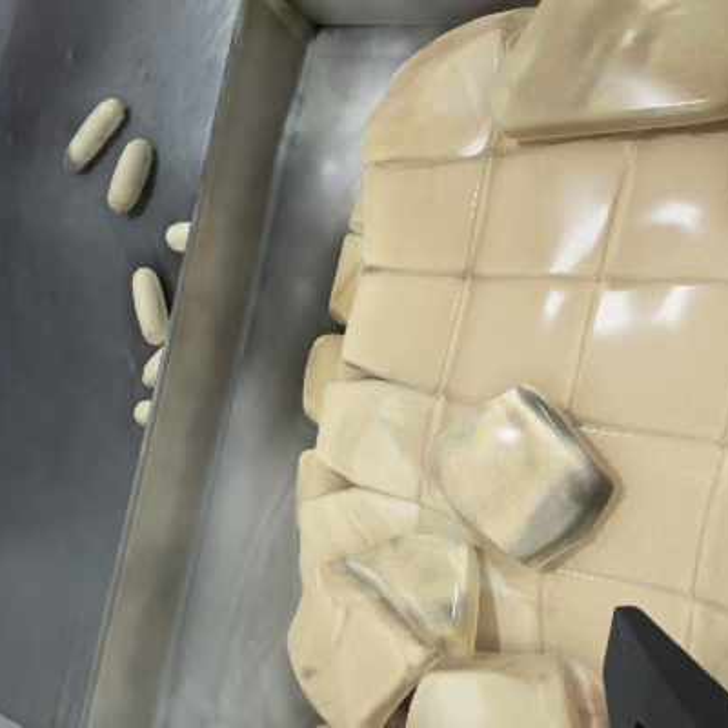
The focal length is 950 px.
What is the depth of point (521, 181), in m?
0.29
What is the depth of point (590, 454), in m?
0.26
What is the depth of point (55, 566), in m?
0.91
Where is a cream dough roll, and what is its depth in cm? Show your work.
Location: (101, 126)
Endpoints: (67, 169), (118, 101)
Size in the image = √((118 − 67)² + (169 − 101)²) = 85 px
Real size ≈ 8.6 cm
Distance = focal length × real size ÷ size in the image = 950 × 8.6 ÷ 85 = 96.1 cm
